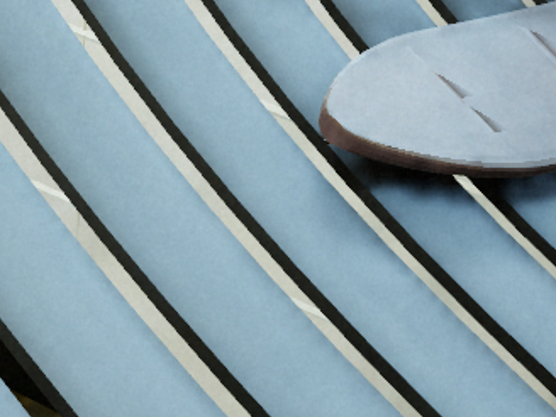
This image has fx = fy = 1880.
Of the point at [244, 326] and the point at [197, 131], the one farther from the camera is the point at [197, 131].
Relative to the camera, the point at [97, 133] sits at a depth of 28.4cm.
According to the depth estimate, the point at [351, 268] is 27.9cm from the camera.
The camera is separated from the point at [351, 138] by 29.3cm.
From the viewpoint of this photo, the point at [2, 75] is 28.8cm away.
